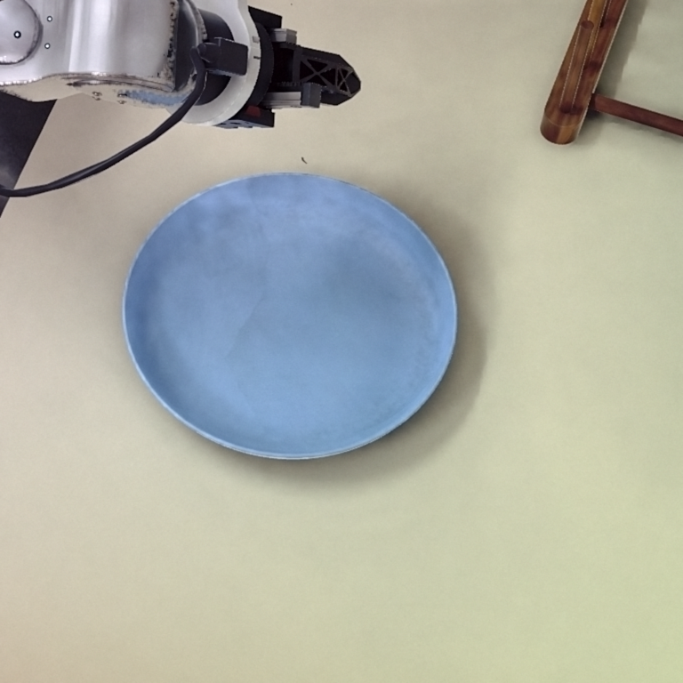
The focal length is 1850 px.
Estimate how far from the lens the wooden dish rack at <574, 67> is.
around 1.118 metres
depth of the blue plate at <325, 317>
around 1.082 metres
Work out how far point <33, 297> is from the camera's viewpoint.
around 1.083 metres
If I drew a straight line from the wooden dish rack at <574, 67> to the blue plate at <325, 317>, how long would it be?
around 0.216 metres
